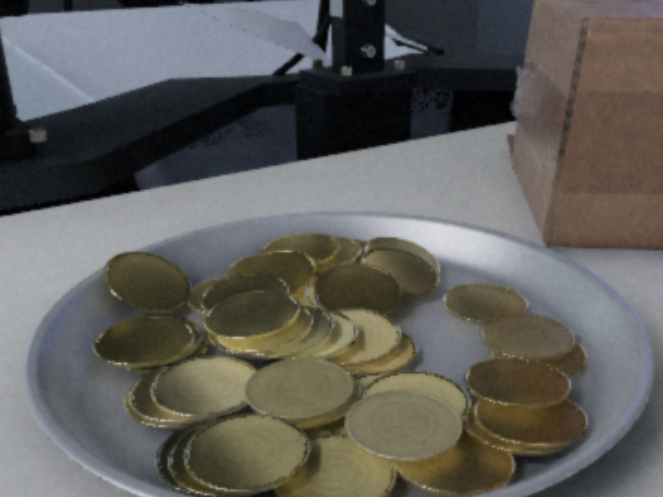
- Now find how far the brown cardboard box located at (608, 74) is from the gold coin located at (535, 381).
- 15.2 cm.
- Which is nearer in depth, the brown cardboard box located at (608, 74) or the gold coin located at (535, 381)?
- The gold coin.
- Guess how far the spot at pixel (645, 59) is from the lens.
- 31.9 cm.
